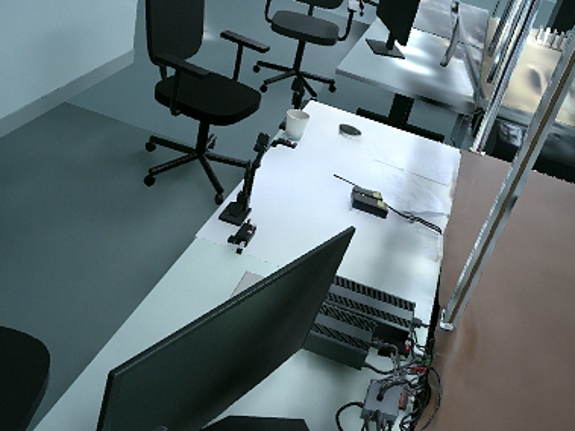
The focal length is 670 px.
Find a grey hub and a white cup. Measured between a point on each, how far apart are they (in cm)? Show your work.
Grey hub: at (387, 404), depth ≈ 147.3 cm
White cup: at (298, 126), depth ≈ 250.1 cm
Difference in the image plane ≈ 77.2 cm
Depth difference = 250.1 − 147.3 = 102.8 cm
Straight-line distance = √(difference in the image plane² + depth difference²) = √(77.2² + 102.8²) = 128.6 cm
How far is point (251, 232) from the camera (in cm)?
189.7
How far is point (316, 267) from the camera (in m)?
1.16
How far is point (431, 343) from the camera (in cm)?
175.5
